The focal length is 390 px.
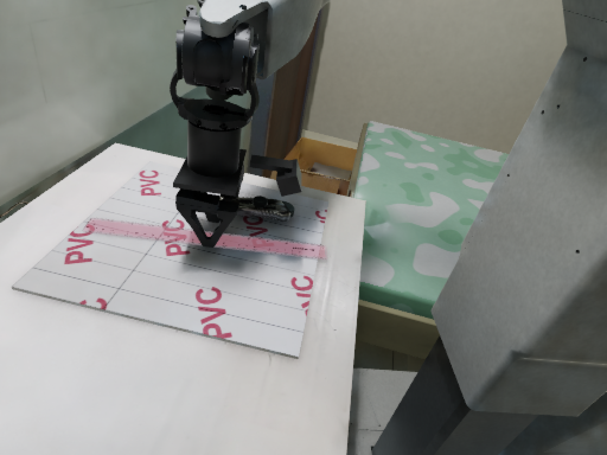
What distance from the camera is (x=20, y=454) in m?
0.293

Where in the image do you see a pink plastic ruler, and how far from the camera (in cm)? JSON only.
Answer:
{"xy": [180, 236], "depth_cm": 50.7}

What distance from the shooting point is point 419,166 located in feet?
5.295

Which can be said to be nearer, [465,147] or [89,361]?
[89,361]

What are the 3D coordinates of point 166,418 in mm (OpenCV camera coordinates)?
(-115, 161, 330)

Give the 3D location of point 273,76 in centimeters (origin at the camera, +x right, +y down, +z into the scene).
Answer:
(-11.3, -56.3, 146.0)

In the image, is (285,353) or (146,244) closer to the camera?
(285,353)

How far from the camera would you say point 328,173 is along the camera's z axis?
200.0 centimetres

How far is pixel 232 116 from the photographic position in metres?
0.406

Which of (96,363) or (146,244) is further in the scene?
(146,244)

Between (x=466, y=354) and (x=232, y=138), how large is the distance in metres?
0.390

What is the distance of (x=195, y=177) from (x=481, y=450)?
583 millimetres

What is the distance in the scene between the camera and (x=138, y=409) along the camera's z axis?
0.333 m

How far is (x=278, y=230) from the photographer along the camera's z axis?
555 mm

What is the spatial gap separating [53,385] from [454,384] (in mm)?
483

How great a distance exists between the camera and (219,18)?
33.8cm

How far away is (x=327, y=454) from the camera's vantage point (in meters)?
0.329

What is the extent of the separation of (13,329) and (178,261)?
6.69 inches

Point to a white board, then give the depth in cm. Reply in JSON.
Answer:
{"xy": [136, 280], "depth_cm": 43.9}
